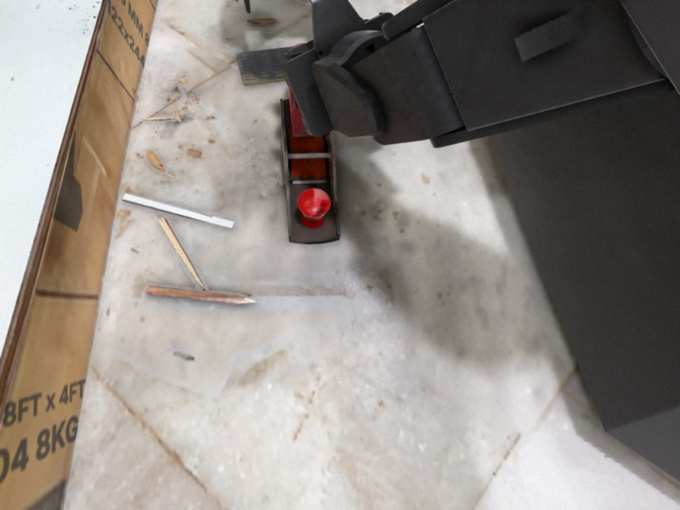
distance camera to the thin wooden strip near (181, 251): 461mm
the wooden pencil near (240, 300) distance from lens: 439mm
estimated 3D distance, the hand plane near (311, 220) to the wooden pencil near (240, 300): 99mm
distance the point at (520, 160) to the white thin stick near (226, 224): 276mm
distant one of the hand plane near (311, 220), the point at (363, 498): the hand plane near (311, 220)
